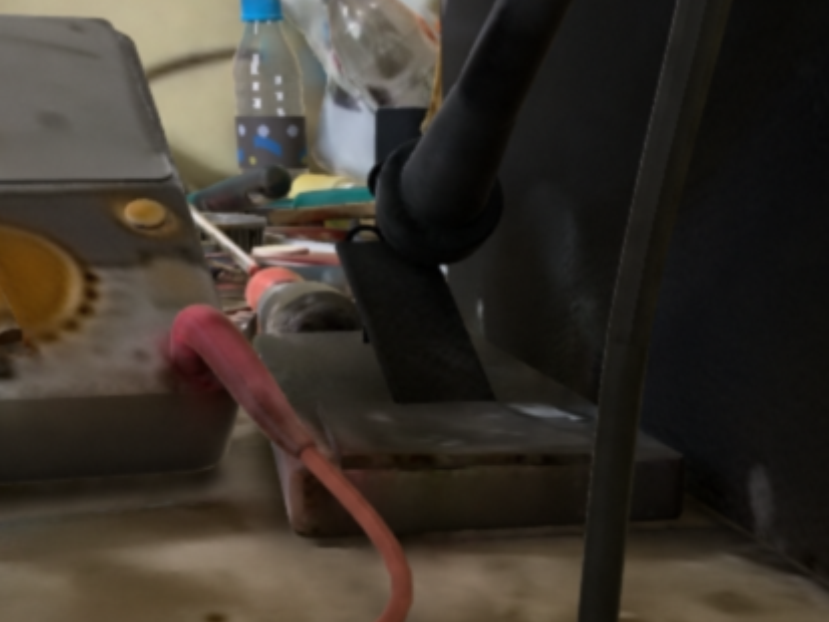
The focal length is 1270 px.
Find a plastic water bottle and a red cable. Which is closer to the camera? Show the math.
Plastic water bottle: pixel (271, 125), depth: about 89.9 cm
Red cable: pixel (404, 596), depth: about 19.4 cm
Compare the depths: 19.4 < 89.9
Closer to the camera: red cable
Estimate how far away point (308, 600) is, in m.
0.21
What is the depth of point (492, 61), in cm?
24.3
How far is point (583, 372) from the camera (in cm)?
32.0
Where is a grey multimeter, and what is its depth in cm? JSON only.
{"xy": [35, 165], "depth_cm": 30.3}
